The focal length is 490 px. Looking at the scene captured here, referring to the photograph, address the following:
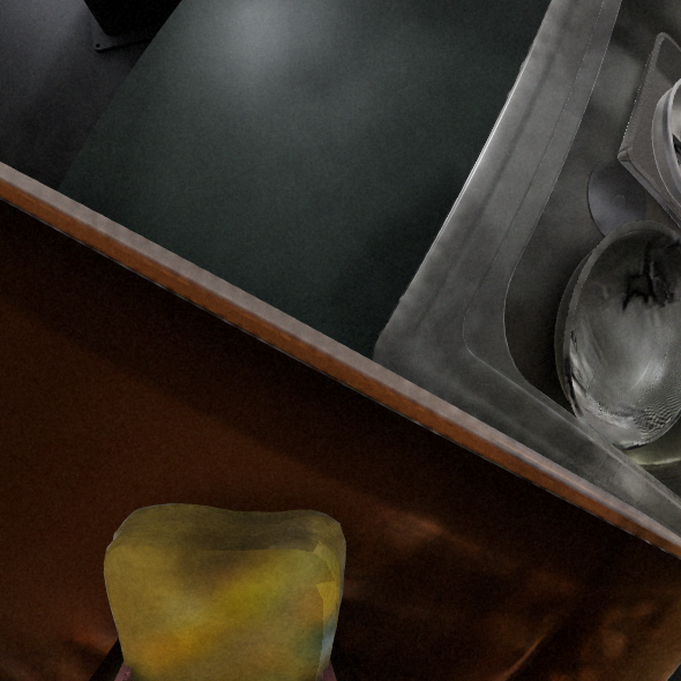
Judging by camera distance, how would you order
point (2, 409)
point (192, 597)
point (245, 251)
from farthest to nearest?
point (245, 251) → point (2, 409) → point (192, 597)

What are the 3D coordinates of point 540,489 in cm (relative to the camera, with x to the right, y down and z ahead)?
(8.4, 6.1, 18.6)

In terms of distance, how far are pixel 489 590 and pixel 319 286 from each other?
15.2 centimetres

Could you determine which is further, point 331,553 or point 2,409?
point 2,409

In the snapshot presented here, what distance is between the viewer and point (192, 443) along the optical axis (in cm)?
15.7

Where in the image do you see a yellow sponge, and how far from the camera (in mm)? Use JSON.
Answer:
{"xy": [244, 629], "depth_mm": 104}

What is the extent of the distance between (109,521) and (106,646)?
0.220 feet

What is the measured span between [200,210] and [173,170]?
21 millimetres

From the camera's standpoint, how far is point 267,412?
16.0 cm

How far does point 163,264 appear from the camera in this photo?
88 mm

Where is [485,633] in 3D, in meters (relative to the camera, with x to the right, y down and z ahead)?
(0.072, 0.133, 0.194)

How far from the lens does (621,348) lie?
433 mm

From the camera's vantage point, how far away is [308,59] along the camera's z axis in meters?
0.189

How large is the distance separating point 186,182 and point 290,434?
0.110 meters

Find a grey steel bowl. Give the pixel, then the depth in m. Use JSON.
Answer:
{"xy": [610, 371], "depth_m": 0.433}

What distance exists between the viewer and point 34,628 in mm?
156

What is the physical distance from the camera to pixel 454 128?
0.205m

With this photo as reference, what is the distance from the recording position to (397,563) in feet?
0.585

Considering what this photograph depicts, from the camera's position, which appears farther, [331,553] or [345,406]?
[345,406]
